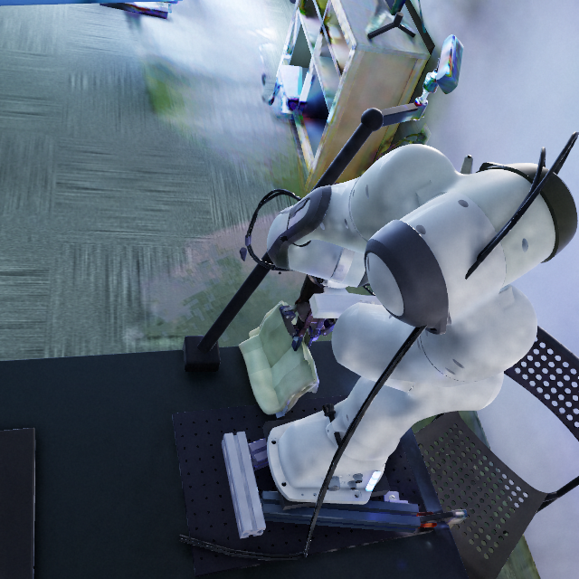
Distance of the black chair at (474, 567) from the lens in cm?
About 148.0 centimetres.
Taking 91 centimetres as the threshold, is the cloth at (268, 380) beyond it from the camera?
Yes.
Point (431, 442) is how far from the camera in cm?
About 166.7 centimetres.
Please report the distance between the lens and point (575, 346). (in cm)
About 172.6 centimetres.
